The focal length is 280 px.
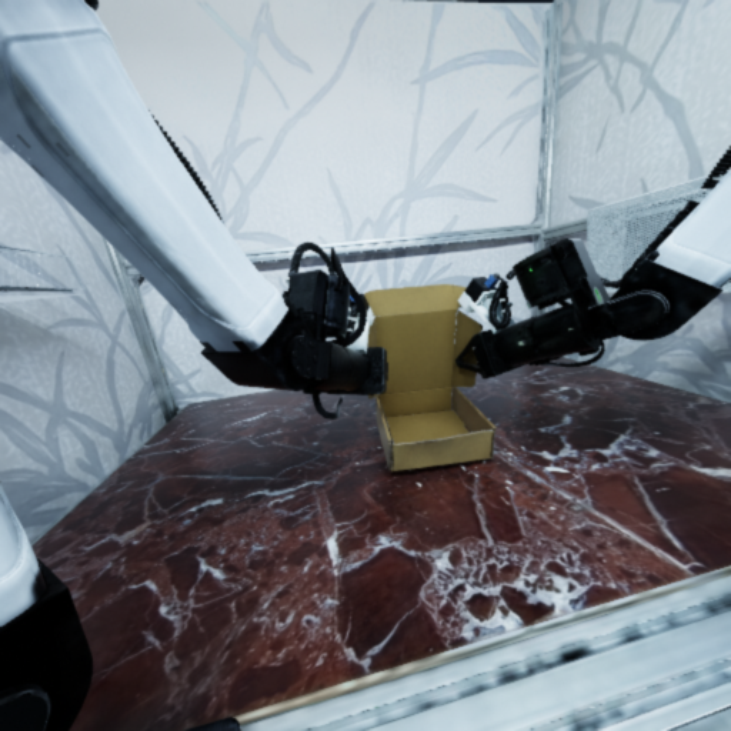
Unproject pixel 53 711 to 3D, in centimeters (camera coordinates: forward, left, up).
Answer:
(11.7, 13.0, -14.4)

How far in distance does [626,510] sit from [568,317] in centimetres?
22.5

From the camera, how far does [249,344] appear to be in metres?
0.207

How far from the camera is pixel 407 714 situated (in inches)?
7.58

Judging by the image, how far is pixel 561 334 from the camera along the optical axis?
327mm

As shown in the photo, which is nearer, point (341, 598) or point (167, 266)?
point (167, 266)

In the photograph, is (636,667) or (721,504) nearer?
(636,667)

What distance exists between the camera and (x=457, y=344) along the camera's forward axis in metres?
0.491

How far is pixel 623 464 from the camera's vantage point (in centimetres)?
38.2

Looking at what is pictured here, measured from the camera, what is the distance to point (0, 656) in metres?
0.104

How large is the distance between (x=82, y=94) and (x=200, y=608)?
1.243 feet

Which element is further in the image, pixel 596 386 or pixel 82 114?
pixel 596 386

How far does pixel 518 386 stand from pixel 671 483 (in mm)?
339

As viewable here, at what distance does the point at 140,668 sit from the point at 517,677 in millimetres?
293

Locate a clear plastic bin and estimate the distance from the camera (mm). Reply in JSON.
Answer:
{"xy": [16, 284], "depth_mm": 366}

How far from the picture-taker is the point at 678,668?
19.2cm

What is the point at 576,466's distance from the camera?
15.35 inches

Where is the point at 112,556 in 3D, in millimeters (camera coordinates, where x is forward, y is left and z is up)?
(336, 303, -228)
